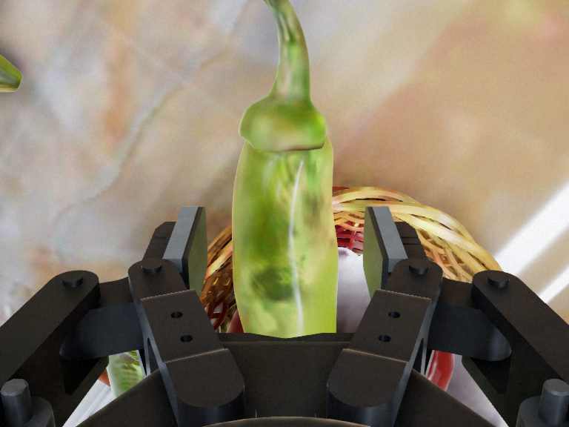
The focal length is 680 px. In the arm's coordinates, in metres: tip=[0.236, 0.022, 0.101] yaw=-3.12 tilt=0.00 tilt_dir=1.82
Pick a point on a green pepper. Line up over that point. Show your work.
Green pepper: pixel (277, 291)
Going straight down, the gripper lands at: (285, 227)
Error right in the picture ~ -0.003 m
Error up in the picture ~ -0.026 m
Picture right, in the arm's axes = (cos(yaw), sin(yaw)) = (cos(-3.12), sin(-3.12)) = (-1.000, -0.022)
Picture up, in the arm's axes = (-sin(yaw), cos(yaw)) = (0.022, -1.000)
Move = error right * picture right + error up * picture up = -0.003 * (-1.000, -0.022) + (-0.026) * (0.022, -1.000) = (0.002, 0.026) m
Goal = tip + move = (0.236, 0.022) + (0.002, 0.026) = (0.238, 0.048) m
Distance to move = sqrt(0.002**2 + 0.026**2) = 0.026 m
Lined up before moving (within 0.02 m)? 0.026 >= 0.02, so no
